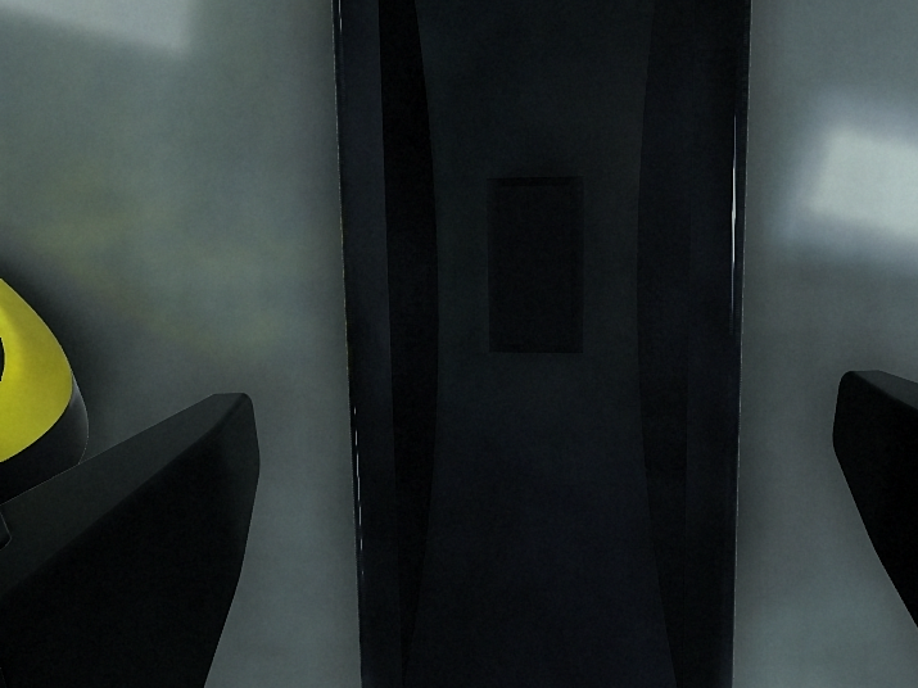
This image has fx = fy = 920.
Aligning with the point at 405,175. Lateral correction? Vertical correction? Roughly is fine. 2 cm left and 3 cm up
Identify whether the end effector should move up or down in the wrist image to point at the point at 405,197. up
How far past the fingertips, in the pointing direction, is the point at 405,175? Roughly is fine. roughly 1 cm
offset fingertips→the point at 506,324, gripper frame, all three axes
Roughly is fine. 0 cm left, 1 cm up and 1 cm forward
